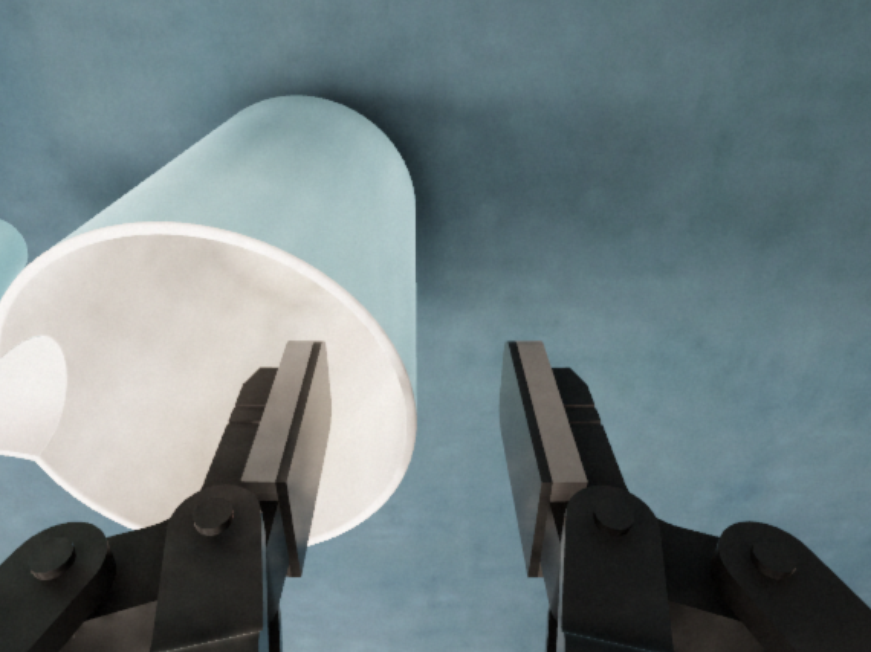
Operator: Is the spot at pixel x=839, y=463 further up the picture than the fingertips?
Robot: no
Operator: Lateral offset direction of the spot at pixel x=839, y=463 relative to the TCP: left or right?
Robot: right
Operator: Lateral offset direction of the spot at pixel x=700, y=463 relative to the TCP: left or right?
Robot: right
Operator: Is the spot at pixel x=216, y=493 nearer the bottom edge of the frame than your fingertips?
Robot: yes
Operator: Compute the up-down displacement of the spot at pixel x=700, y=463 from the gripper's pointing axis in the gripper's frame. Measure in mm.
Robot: down: 114
